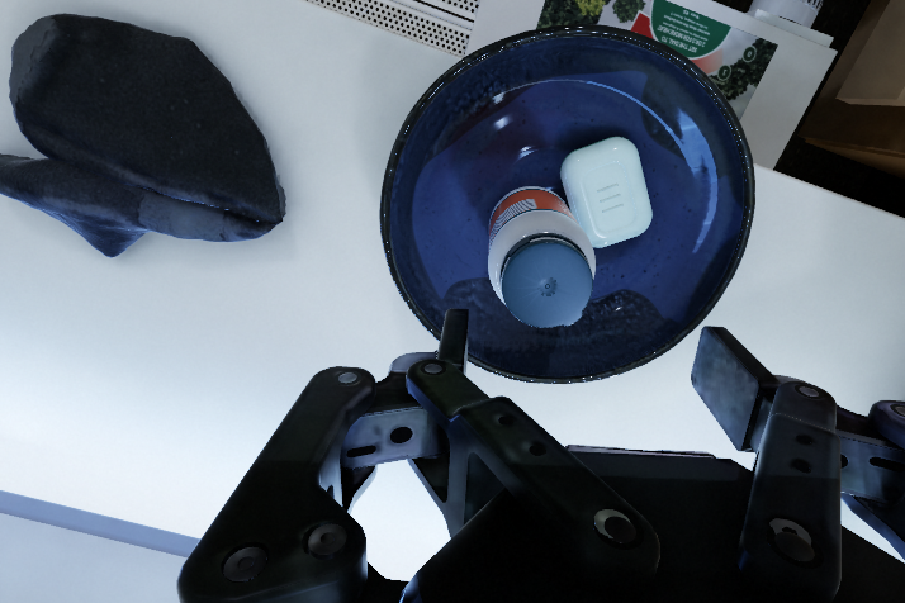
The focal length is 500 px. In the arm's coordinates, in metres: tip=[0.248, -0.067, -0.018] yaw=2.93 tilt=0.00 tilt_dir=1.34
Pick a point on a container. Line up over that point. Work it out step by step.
Container: at (541, 214)
Going straight down, the gripper lands at: (562, 285)
Offset right in the picture ≈ -0.009 m
Offset up in the picture ≈ 0.024 m
Picture right, in the arm's axes = (cos(yaw), sin(yaw)) = (cos(2.93), sin(2.93)) = (-0.978, 0.210)
Picture up, in the arm's axes = (-sin(yaw), cos(yaw)) = (-0.210, -0.978)
Move = offset right × picture right + offset up × picture up = -0.009 × (-0.978, 0.210) + 0.024 × (-0.210, -0.978) = (0.004, -0.025) m
New position = tip + move = (0.248, -0.067) + (0.004, -0.025) = (0.252, -0.092) m
Length of the move = √(0.004² + (-0.025)²) = 0.025 m
Lined up before moving (within 0.02 m)? 0.025 ≥ 0.02, so no
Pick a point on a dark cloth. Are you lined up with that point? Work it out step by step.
Dark cloth: at (108, 95)
Going straight down, the gripper lands at: (562, 285)
Offset right in the picture ≈ -0.240 m
Offset up in the picture ≈ 0.058 m
Picture right, in the arm's axes = (cos(yaw), sin(yaw)) = (cos(2.93), sin(2.93)) = (-0.978, 0.210)
Picture up, in the arm's axes = (-sin(yaw), cos(yaw)) = (-0.210, -0.978)
Move = offset right × picture right + offset up × picture up = -0.240 × (-0.978, 0.210) + 0.058 × (-0.210, -0.978) = (0.223, -0.107) m
New position = tip + move = (0.248, -0.067) + (0.223, -0.107) = (0.471, -0.174) m
Length of the move = √(0.223² + (-0.107)²) = 0.247 m
Lined up (within 0.02 m)? 0.247 ≥ 0.02, so no
